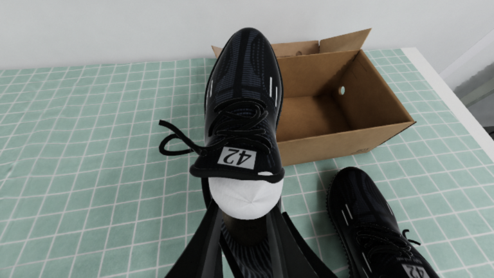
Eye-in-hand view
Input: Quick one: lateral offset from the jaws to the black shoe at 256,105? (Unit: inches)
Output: Right by 0.4 in
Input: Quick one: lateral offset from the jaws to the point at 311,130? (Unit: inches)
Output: Right by 6.6 in
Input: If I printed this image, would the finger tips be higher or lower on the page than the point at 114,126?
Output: Lower
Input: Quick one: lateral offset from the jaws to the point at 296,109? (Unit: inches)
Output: Right by 5.5 in
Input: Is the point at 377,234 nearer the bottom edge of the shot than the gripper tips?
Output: Yes
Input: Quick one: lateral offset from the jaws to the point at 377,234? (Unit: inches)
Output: Right by 7.5 in
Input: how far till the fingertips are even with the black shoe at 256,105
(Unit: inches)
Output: Approximately 2.5 in
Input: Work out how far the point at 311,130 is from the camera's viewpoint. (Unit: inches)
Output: Approximately 16.5 in
